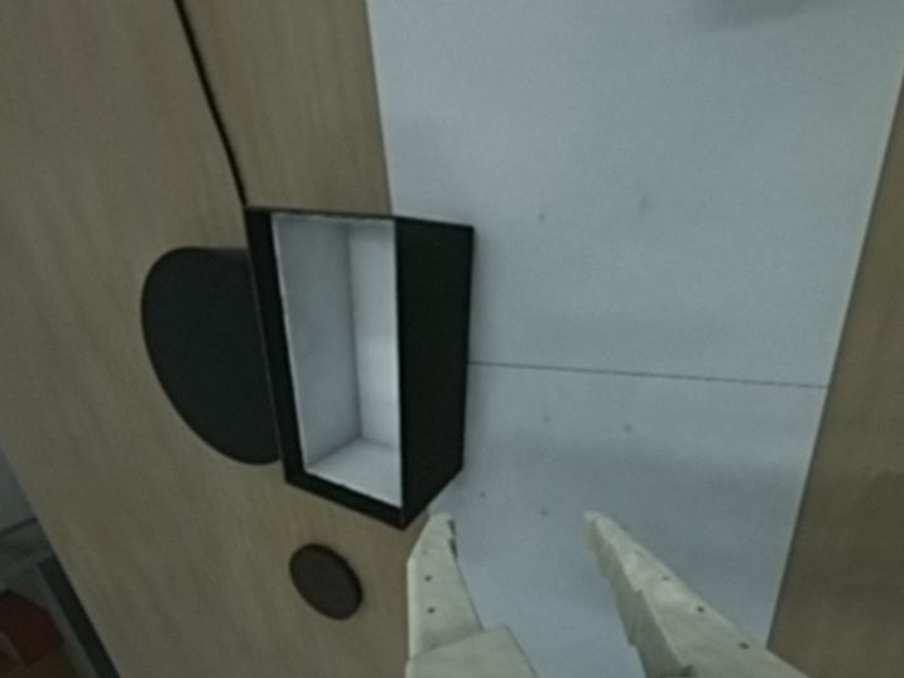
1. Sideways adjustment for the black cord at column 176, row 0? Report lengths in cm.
Left: 20 centimeters.
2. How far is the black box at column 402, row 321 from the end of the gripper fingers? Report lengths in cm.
9 centimeters.
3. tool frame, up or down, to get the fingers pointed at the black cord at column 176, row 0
It's up in the gripper's frame.
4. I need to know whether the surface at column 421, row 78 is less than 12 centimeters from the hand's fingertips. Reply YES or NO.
NO.
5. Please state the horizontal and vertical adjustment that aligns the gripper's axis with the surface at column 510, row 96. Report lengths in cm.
Left: 1 centimeter; up: 16 centimeters.
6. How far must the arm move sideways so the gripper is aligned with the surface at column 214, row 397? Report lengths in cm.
Left: 21 centimeters.
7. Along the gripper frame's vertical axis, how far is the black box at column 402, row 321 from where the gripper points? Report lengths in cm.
Go 6 centimeters up.
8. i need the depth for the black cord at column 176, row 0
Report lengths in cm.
21 centimeters.
